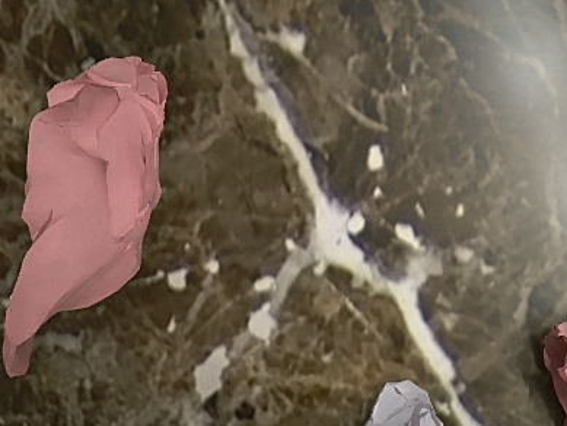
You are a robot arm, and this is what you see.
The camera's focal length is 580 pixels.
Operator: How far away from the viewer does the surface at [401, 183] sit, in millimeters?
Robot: Close to 162 mm.
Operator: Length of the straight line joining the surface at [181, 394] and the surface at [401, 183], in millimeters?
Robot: Roughly 87 mm.
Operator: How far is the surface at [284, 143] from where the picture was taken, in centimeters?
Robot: Close to 16.7 cm.
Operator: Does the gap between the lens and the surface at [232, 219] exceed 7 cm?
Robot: yes
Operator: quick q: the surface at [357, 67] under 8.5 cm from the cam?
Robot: no
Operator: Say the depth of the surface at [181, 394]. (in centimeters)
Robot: Looks like 17.3 cm.
